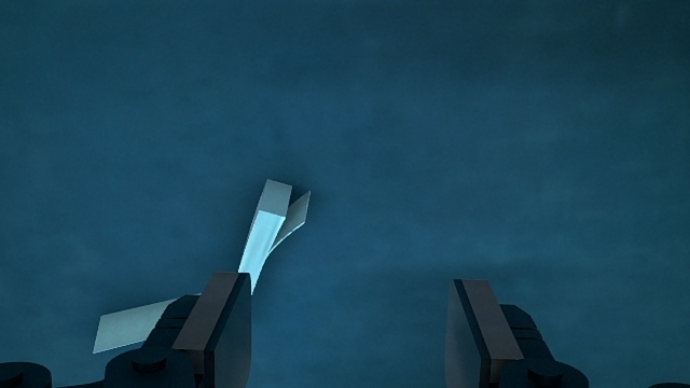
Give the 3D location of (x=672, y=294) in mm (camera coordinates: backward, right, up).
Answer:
(-328, 133, -41)

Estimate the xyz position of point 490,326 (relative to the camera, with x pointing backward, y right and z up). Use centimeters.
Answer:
(-13.3, 2.4, -2.2)

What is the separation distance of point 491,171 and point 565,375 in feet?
0.597

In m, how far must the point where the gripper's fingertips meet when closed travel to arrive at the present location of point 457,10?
0.134

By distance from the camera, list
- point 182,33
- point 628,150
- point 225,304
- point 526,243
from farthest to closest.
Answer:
point 526,243
point 628,150
point 182,33
point 225,304

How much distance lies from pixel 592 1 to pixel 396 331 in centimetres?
16.2

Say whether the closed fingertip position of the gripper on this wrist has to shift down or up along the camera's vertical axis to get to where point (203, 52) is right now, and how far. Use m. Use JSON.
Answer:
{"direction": "up", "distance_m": 0.073}

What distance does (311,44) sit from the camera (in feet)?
0.859

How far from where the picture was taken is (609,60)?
0.263 meters

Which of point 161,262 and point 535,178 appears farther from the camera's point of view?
point 161,262

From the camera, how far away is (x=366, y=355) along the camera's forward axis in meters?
0.355

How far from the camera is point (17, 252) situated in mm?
322

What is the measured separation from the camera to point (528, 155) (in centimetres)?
28.7

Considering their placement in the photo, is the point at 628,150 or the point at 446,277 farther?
the point at 446,277

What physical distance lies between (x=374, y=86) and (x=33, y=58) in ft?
0.373

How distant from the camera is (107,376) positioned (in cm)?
11.1

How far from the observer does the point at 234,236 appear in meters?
0.314

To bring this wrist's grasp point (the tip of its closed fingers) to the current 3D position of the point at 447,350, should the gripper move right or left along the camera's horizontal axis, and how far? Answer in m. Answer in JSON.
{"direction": "right", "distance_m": 0.019}

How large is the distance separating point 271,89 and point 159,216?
0.240 ft

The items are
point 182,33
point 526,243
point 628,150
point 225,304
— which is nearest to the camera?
point 225,304

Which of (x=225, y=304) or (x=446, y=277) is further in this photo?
(x=446, y=277)

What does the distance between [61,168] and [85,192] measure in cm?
1.3

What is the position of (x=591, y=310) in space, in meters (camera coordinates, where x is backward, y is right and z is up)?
(-0.335, 0.102, -0.049)

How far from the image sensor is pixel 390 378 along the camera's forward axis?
1.197 ft

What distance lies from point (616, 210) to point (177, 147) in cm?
16.4

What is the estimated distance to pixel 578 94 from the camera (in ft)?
0.889

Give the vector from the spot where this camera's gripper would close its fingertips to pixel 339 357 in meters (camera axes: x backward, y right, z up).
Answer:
(-0.202, -0.003, -0.046)
